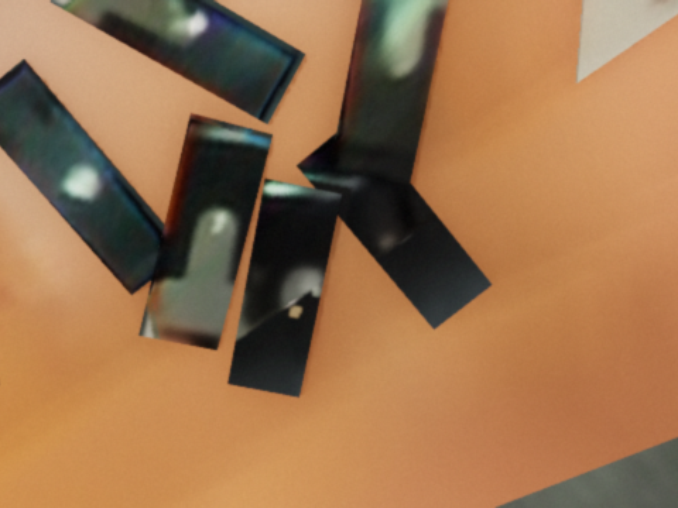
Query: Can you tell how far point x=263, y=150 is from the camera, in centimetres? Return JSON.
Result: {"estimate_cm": 21.4}
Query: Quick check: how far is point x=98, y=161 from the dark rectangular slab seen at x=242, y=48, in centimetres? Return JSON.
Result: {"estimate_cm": 4.9}
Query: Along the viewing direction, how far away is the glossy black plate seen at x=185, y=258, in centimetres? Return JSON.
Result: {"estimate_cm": 21.9}
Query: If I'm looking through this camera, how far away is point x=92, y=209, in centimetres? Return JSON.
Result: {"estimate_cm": 21.8}
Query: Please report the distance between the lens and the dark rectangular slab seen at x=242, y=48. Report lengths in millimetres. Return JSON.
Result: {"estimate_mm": 208}
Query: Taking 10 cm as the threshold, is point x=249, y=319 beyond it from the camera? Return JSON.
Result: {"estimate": true}
